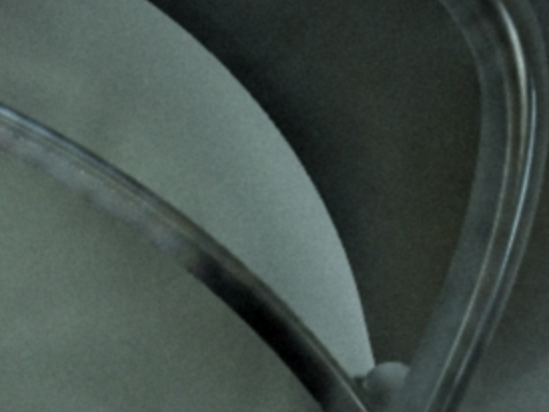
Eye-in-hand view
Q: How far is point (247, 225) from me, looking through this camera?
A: I'd say 0.117 m.
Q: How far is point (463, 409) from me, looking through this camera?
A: I'd say 0.179 m.
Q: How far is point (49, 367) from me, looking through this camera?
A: I'd say 0.174 m.
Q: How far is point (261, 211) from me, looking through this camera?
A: I'd say 0.124 m.
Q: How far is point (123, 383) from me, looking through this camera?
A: I'd say 0.175 m.
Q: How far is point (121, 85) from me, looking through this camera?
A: I'd say 0.120 m.
